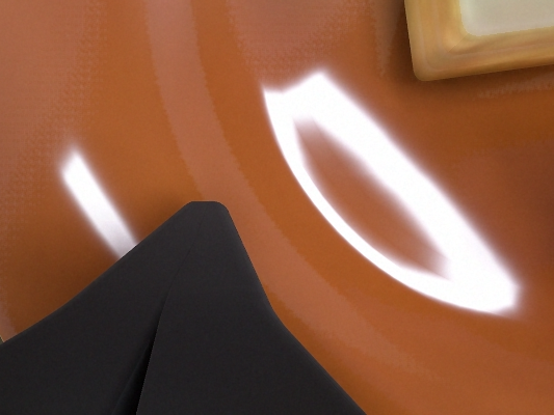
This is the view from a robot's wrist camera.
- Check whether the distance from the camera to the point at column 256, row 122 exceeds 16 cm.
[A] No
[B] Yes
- [A] No
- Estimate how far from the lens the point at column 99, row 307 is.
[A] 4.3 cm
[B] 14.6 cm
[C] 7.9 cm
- [A] 4.3 cm
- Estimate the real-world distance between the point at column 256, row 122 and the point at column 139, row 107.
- 1.9 cm
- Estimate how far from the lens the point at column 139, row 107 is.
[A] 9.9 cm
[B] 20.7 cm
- [A] 9.9 cm
